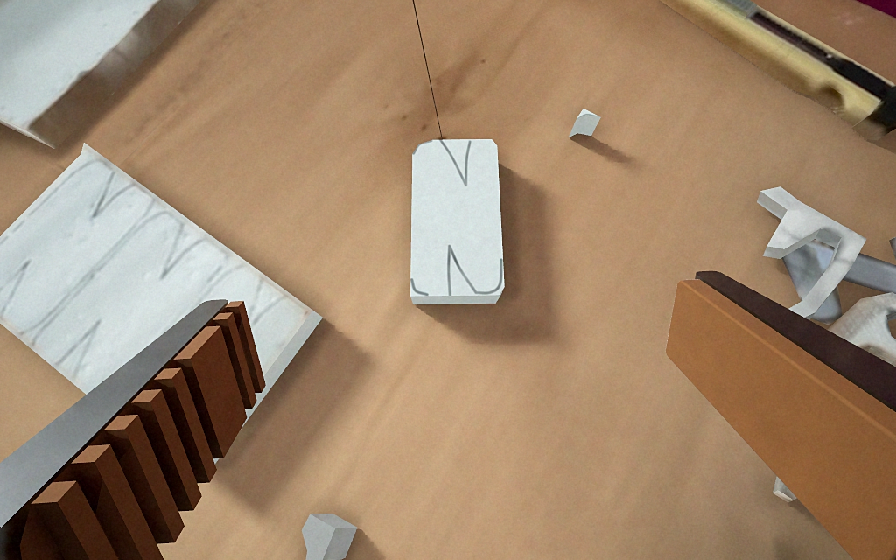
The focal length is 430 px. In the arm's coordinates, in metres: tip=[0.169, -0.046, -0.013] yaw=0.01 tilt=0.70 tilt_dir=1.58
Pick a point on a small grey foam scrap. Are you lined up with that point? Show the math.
Small grey foam scrap: pixel (335, 531)
Going straight down, the gripper lands at: (457, 372)
Gap right in the picture ≈ -0.040 m
Gap up in the picture ≈ -0.046 m
Picture right, in the arm's axes = (cos(yaw), sin(yaw)) = (cos(0.01), sin(0.01)) = (1.000, 0.010)
Picture up, in the arm's axes = (-sin(yaw), cos(yaw)) = (-0.010, 1.000)
Move = gap right · picture right + gap up · picture up = -0.040 · (1.000, 0.010) + (-0.046) · (-0.010, 1.000) = (-0.040, -0.046) m
New position = tip + move = (0.169, -0.046) + (-0.040, -0.046) = (0.129, -0.092) m
Length of the move = √((-0.040)² + (-0.046)²) = 0.061 m
Lined up (within 0.02 m)? 0.061 ≥ 0.02, so no
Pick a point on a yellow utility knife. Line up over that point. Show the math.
Yellow utility knife: pixel (772, 42)
Going straight down, the gripper lands at: (457, 372)
Gap right in the picture ≈ 0.143 m
Gap up in the picture ≈ 0.130 m
Picture right, in the arm's axes = (cos(yaw), sin(yaw)) = (cos(0.01), sin(0.01)) = (1.000, 0.010)
Picture up, in the arm's axes = (-sin(yaw), cos(yaw)) = (-0.010, 1.000)
Move = gap right · picture right + gap up · picture up = 0.143 · (1.000, 0.010) + 0.130 · (-0.010, 1.000) = (0.142, 0.131) m
New position = tip + move = (0.169, -0.046) + (0.142, 0.131) = (0.311, 0.085) m
Length of the move = √(0.142² + 0.131²) = 0.193 m
Already lined up (within 0.02 m)? 0.193 ≥ 0.02, so no
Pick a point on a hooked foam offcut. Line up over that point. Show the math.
Hooked foam offcut: pixel (816, 226)
Going straight down, the gripper lands at: (457, 372)
Gap right in the picture ≈ 0.133 m
Gap up in the picture ≈ 0.044 m
Picture right, in the arm's axes = (cos(yaw), sin(yaw)) = (cos(0.01), sin(0.01)) = (1.000, 0.010)
Picture up, in the arm's axes = (-sin(yaw), cos(yaw)) = (-0.010, 1.000)
Move = gap right · picture right + gap up · picture up = 0.133 · (1.000, 0.010) + 0.044 · (-0.010, 1.000) = (0.133, 0.045) m
New position = tip + move = (0.169, -0.046) + (0.133, 0.045) = (0.302, -0.001) m
Length of the move = √(0.133² + 0.045²) = 0.140 m
Already lined up (within 0.02 m)? 0.140 ≥ 0.02, so no
